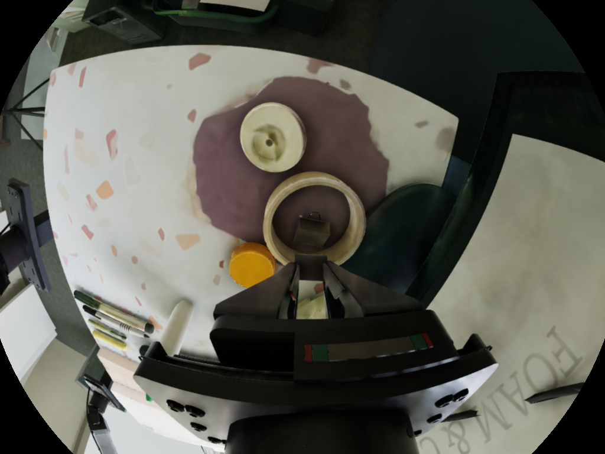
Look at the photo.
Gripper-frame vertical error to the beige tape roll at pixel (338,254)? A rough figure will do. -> Down by 2 cm
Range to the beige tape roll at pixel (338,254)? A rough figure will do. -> Approx. 20 cm
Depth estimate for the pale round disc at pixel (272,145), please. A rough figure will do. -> Approx. 16 cm
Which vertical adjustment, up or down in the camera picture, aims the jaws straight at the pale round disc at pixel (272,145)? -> Up
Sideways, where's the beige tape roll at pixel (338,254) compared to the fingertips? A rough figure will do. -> Right by 3 cm
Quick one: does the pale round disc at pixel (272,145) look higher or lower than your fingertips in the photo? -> Higher
